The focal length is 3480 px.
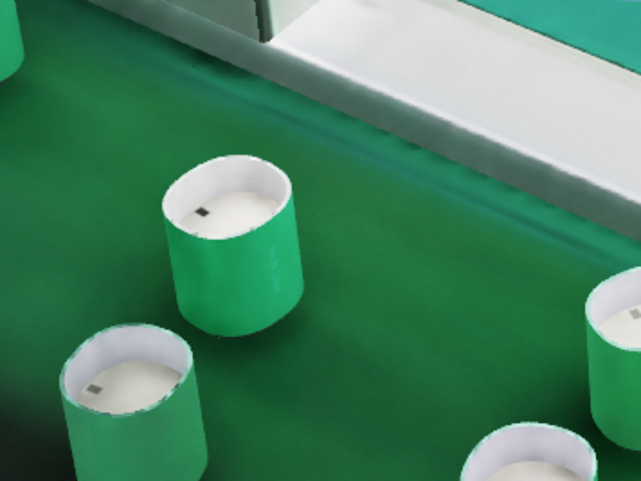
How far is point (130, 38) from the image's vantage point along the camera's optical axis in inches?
37.07

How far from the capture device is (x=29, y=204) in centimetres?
89.2

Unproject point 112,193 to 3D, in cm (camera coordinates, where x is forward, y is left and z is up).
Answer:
(89.2, 5.3, 1.2)

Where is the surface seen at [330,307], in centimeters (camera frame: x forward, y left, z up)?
(85.1, -0.2, -1.6)

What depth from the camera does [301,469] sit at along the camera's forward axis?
80.9 cm

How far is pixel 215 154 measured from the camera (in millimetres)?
900

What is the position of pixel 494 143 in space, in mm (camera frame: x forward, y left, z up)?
(875, -44, 24)

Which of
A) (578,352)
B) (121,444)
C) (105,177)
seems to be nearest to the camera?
(121,444)

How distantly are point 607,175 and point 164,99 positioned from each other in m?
0.129

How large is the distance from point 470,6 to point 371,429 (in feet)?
0.489

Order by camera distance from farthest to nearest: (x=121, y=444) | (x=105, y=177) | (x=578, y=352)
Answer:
(x=105, y=177) → (x=578, y=352) → (x=121, y=444)

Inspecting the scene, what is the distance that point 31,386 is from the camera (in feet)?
2.752

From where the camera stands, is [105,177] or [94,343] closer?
[94,343]

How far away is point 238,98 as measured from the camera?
0.917 metres

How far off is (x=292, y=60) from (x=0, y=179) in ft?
0.269

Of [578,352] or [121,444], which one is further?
[578,352]

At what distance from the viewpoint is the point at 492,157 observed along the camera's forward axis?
878mm

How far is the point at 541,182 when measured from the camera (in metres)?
0.871

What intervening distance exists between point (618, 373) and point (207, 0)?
0.191 meters

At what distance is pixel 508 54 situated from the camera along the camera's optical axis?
90.0 cm

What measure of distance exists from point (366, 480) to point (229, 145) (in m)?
0.132

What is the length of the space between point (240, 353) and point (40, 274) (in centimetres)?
6.1

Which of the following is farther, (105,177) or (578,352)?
(105,177)
